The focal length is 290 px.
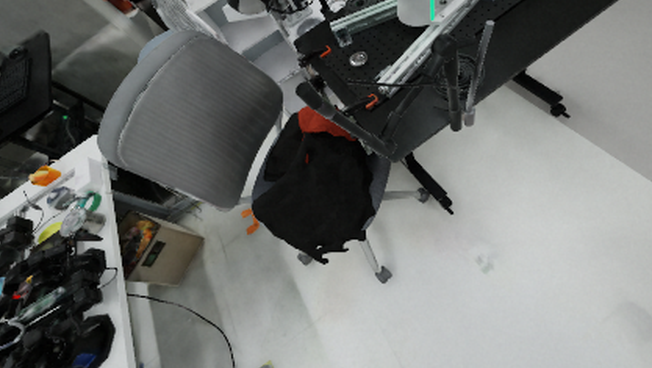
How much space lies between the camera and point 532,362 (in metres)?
0.992

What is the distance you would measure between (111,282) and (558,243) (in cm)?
162.2

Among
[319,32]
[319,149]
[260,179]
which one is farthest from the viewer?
[260,179]

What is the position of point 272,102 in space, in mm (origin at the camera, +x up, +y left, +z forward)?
(300, 177, 1087)

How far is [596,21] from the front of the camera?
1.293 meters

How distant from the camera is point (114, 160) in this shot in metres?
0.793

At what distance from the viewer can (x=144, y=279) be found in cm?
163.8

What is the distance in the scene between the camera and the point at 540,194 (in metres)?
1.152

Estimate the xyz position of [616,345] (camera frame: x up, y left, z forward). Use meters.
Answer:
(-0.576, -1.034, 0.893)

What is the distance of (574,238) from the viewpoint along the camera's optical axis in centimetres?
104.3

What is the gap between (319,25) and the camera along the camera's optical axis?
0.971 metres

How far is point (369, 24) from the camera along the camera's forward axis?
844 mm

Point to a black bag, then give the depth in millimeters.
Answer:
(305, 218), 807 millimeters

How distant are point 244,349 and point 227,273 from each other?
0.388m

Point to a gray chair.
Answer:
(155, 115)

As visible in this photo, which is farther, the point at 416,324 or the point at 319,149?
the point at 416,324

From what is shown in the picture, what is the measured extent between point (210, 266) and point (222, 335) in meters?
0.364

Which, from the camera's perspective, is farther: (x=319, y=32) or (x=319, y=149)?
(x=319, y=32)

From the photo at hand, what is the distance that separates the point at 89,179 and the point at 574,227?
75.75 inches
